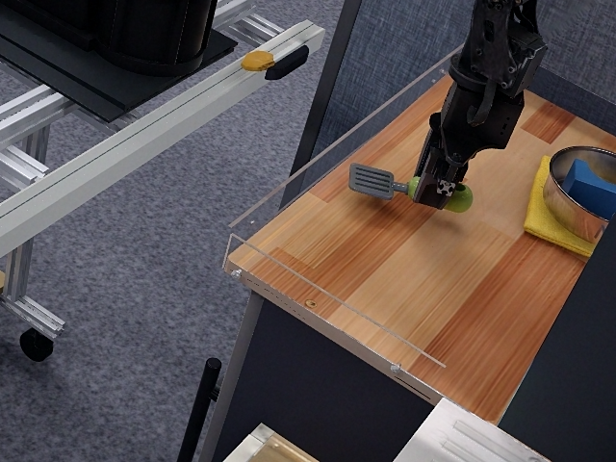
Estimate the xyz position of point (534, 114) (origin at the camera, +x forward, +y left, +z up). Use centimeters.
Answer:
(100.2, -19.7, 10.2)

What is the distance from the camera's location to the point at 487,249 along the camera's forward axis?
0.833 metres

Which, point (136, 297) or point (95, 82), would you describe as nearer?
point (95, 82)

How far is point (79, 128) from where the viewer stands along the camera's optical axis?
1822 millimetres

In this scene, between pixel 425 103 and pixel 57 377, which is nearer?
pixel 425 103

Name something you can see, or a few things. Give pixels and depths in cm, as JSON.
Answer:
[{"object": "yellow napkin", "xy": [542, 225], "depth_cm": 86.1}]

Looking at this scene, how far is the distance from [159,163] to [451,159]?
1.106 meters

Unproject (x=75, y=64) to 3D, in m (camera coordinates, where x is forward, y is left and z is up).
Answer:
(0.860, 0.174, 0.125)

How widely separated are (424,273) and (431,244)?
0.034m

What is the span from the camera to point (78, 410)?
4.571 ft

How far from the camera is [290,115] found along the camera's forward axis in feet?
6.591

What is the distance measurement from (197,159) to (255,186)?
10.4 cm

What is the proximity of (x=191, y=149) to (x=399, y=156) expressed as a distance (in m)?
0.997

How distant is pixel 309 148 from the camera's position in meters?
1.234

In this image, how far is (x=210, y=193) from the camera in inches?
70.14

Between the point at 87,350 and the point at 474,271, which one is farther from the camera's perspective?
the point at 87,350

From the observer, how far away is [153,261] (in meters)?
1.631

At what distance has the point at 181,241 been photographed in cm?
168.0
